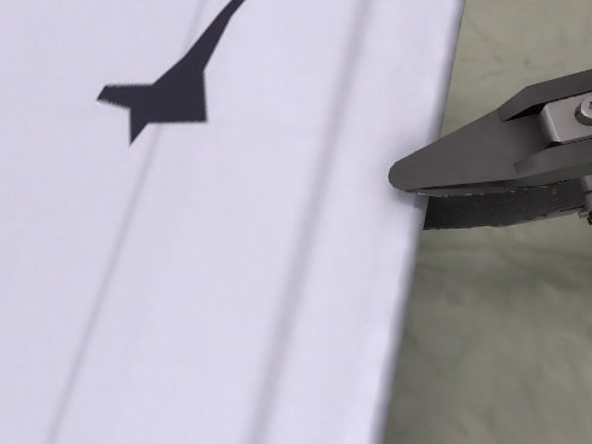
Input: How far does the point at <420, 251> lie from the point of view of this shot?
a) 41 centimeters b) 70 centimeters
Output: a
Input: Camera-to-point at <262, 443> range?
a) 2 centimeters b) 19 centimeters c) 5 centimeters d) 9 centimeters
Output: d
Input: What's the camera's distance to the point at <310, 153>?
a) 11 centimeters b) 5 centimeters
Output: a
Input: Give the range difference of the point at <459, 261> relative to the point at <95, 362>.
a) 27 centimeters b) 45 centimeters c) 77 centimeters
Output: a
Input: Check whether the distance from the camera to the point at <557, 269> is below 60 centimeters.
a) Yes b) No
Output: a
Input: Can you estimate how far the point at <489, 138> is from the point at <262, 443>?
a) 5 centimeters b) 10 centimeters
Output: b
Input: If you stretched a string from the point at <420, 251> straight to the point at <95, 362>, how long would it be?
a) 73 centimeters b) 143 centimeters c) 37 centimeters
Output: c
